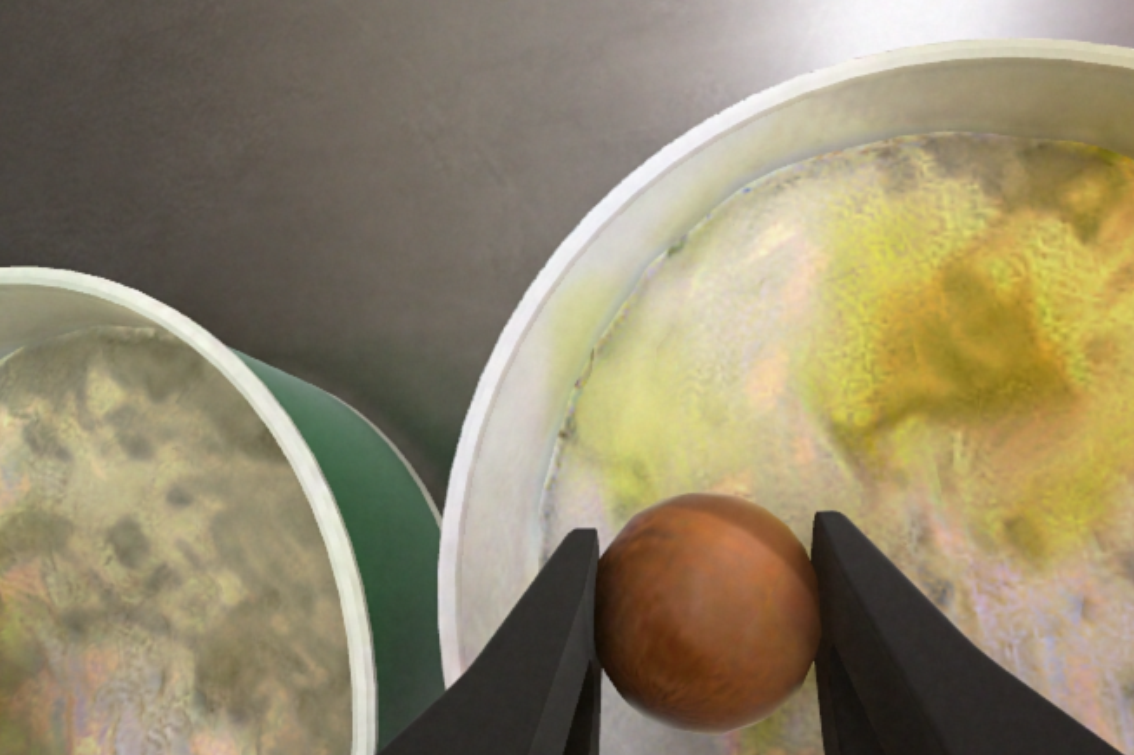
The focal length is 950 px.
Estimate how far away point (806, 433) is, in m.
0.160
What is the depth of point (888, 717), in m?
0.075
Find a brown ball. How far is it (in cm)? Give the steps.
Pixel: (735, 658)
Endpoints: (707, 491), (707, 733)
Size in the image = 733 - 491 = 242 px
True size ≈ 2.5 cm
Distance = focal length · true size / size in the image = 950 · 2.5 / 242 = 9.8 cm
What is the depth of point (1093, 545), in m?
0.151
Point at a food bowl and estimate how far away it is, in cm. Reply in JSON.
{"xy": [495, 552], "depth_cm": 16.1}
